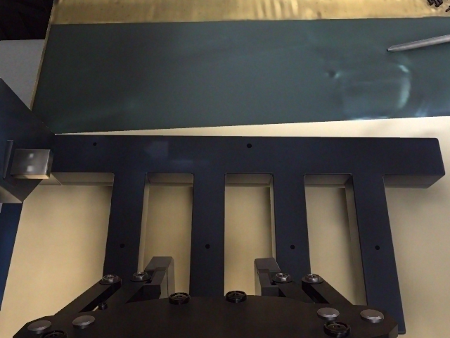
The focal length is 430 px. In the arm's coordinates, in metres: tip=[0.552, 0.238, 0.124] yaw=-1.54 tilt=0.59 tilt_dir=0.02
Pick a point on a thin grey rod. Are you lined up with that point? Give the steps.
Thin grey rod: pixel (399, 47)
Spot straight below the gripper: (215, 291)
Offset right in the picture ≈ 0.121 m
Offset up in the picture ≈ 0.163 m
Picture right, in the arm's axes = (cos(yaw), sin(yaw)) = (cos(-1.54), sin(-1.54)) = (0.031, -1.000)
Picture up, in the arm's axes = (-sin(yaw), cos(yaw)) = (1.000, 0.031)
Move = offset right · picture right + offset up · picture up = 0.121 · (0.031, -1.000) + 0.163 · (1.000, 0.031) = (0.167, -0.116) m
Goal = tip + move = (0.552, 0.238) + (0.167, -0.116) = (0.719, 0.122) m
Distance to move = √(0.167² + (-0.116)²) = 0.203 m
Lined up (within 0.02 m)? 0.203 ≥ 0.02, so no
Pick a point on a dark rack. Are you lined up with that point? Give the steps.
Dark rack: pixel (403, 162)
Spot straight below the gripper: (215, 291)
Offset right in the picture ≈ 0.098 m
Offset up in the picture ≈ 0.065 m
Picture right, in the arm's axes = (cos(yaw), sin(yaw)) = (cos(-1.54), sin(-1.54)) = (0.031, -1.000)
Picture up, in the arm's axes = (-sin(yaw), cos(yaw)) = (1.000, 0.031)
Move = offset right · picture right + offset up · picture up = 0.098 · (0.031, -1.000) + 0.065 · (1.000, 0.031) = (0.068, -0.096) m
Goal = tip + move = (0.552, 0.238) + (0.068, -0.096) = (0.620, 0.142) m
Distance to move = √(0.068² + (-0.096)²) = 0.118 m
Lined up (within 0.02 m)? 0.118 ≥ 0.02, so no
